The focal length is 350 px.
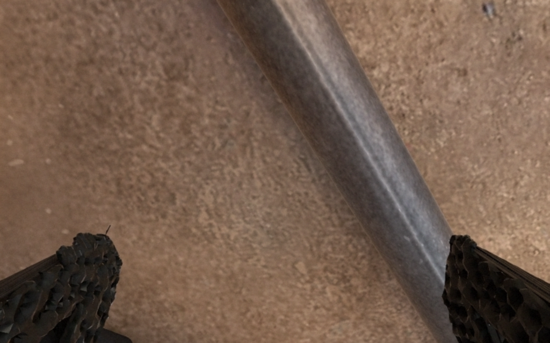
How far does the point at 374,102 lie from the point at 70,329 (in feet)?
0.65

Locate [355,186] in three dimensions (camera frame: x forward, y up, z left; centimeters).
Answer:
(23.8, -1.0, -5.4)

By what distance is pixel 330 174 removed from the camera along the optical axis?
25.1 centimetres

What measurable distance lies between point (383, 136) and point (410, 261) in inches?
3.77

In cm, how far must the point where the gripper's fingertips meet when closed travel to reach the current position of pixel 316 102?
13.6

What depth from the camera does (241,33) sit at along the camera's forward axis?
21.7 cm

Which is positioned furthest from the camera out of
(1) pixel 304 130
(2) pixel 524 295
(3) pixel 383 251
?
(3) pixel 383 251

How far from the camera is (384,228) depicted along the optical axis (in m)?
0.25

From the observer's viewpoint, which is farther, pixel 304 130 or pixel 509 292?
pixel 304 130

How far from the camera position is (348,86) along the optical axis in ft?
0.70

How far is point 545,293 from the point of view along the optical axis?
0.07 m

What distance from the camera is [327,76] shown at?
21.0cm

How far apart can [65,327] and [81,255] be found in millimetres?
16

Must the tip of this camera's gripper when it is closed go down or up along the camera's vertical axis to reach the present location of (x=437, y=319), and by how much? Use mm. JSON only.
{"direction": "down", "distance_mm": 93}

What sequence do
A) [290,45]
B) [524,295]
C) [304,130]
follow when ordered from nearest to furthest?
[524,295]
[290,45]
[304,130]

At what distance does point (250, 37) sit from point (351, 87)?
68 mm

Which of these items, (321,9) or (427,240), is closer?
(321,9)

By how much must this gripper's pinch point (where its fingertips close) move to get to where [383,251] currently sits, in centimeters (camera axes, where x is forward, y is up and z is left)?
(16.5, -3.7, -8.0)

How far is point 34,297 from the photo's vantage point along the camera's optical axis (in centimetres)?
6.9

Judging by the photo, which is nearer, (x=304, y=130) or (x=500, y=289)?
(x=500, y=289)

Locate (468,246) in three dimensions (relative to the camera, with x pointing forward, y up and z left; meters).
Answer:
(0.086, -0.018, -0.047)

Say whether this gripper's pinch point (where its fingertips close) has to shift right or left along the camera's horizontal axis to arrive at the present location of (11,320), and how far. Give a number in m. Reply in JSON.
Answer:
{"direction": "left", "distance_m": 0.048}

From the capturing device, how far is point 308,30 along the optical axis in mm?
202

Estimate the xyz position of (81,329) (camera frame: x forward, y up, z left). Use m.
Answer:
(0.086, -0.039, 0.047)

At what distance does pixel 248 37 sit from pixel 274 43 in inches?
0.73

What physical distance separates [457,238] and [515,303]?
0.02 m

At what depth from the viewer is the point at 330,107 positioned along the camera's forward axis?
0.709 feet
